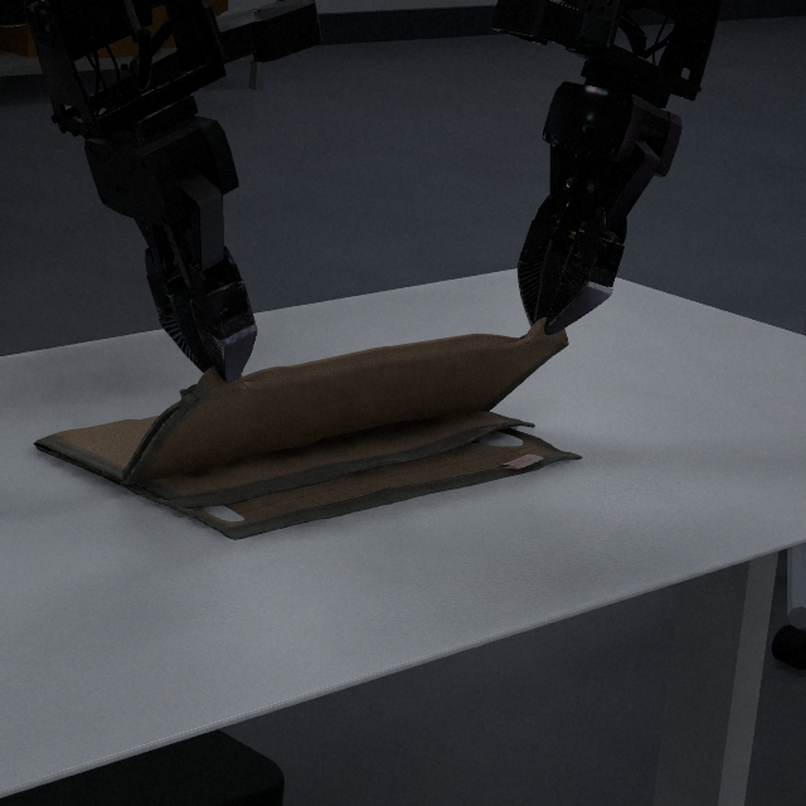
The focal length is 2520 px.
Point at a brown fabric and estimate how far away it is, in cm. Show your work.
Pixel: (394, 416)
Opposite edges: (294, 365), (329, 518)
Span in pixels = √((329 − 294)² + (518 − 365)²) = 157 px
Physical span ≈ 10.3 cm
Depth = focal length × physical span ÷ span in pixels = 2520 × 10.3 ÷ 157 = 165.3 cm
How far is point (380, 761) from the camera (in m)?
3.132
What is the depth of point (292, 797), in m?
3.013
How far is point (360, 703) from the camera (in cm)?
329.0
